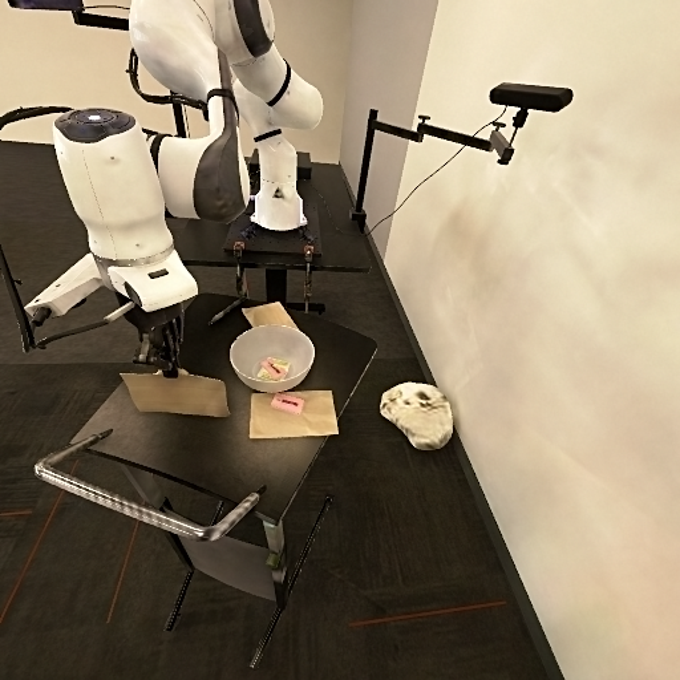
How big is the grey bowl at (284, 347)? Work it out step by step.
Physical span: about 16.9 cm
Edge pixels: (230, 359), (313, 359)
Span in pixels = 313 - 230 = 83 px
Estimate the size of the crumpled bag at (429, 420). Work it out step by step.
Physical span: about 37.7 cm
Edge pixels: (395, 386), (448, 440)
Span in pixels = sqrt((448 - 395)^2 + (440 - 386)^2) = 76 px
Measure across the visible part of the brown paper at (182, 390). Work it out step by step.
Physical span: about 16.2 cm
Edge pixels: (127, 387), (225, 394)
Span in pixels = sqrt((225 - 127)^2 + (394 - 387)^2) = 98 px
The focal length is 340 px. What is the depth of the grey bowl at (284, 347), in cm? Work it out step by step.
Distance = focal length * physical span / span in pixels = 340 * 16.9 / 83 = 69.2 cm
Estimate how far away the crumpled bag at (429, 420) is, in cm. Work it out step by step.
Distance = focal length * physical span / span in pixels = 340 * 37.7 / 76 = 168.7 cm
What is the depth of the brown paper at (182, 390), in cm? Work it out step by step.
Distance = focal length * physical span / span in pixels = 340 * 16.2 / 98 = 56.2 cm
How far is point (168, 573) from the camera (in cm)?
123.9
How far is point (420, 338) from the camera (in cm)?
220.4
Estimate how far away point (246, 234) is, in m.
1.069
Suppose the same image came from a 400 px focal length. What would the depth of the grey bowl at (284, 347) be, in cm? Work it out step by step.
Distance = focal length * physical span / span in pixels = 400 * 16.9 / 83 = 81.4 cm
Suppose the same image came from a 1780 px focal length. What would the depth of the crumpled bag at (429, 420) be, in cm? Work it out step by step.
Distance = focal length * physical span / span in pixels = 1780 * 37.7 / 76 = 883.0 cm
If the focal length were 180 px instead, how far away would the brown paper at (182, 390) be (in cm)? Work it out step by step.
Distance = focal length * physical span / span in pixels = 180 * 16.2 / 98 = 29.8 cm
